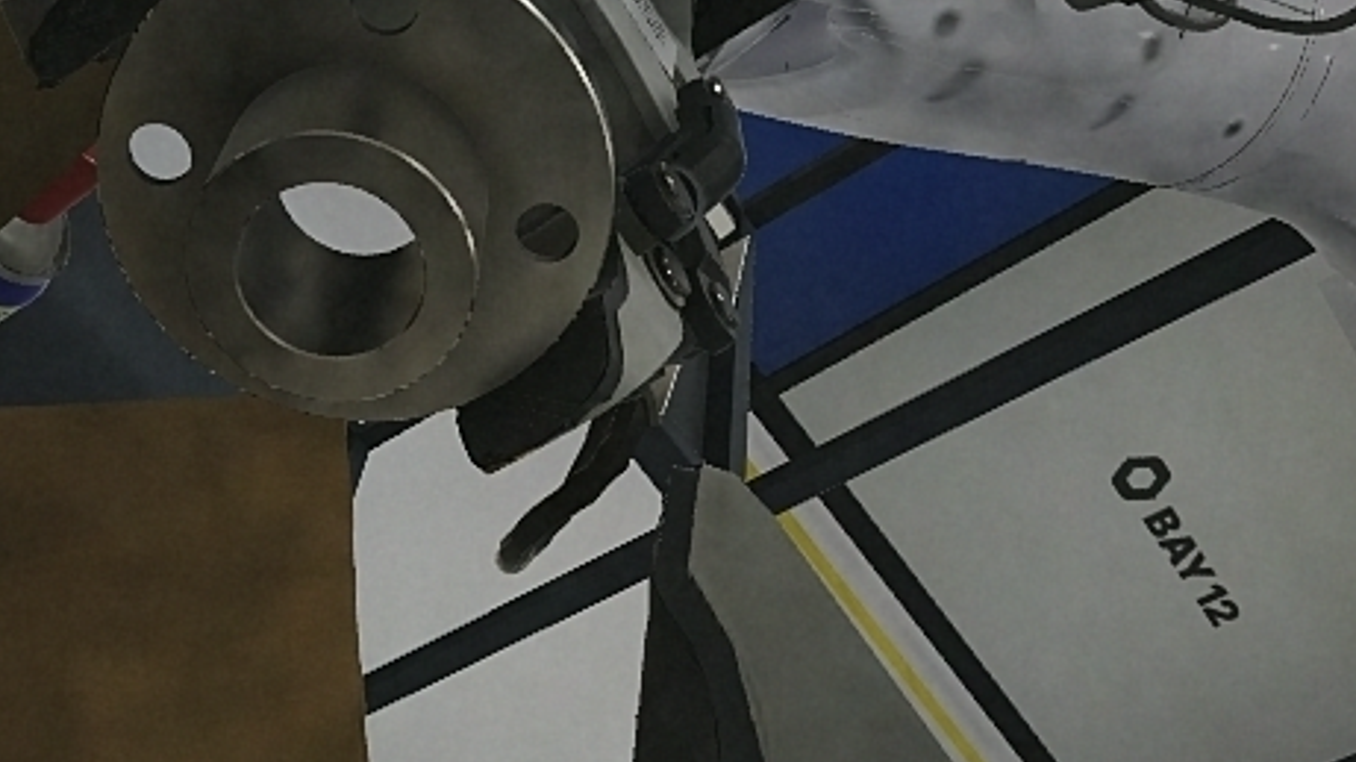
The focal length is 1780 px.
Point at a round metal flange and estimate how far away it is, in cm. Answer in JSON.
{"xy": [483, 98], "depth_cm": 18.2}
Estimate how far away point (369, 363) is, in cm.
17.6
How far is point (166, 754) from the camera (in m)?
0.344
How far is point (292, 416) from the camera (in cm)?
40.5
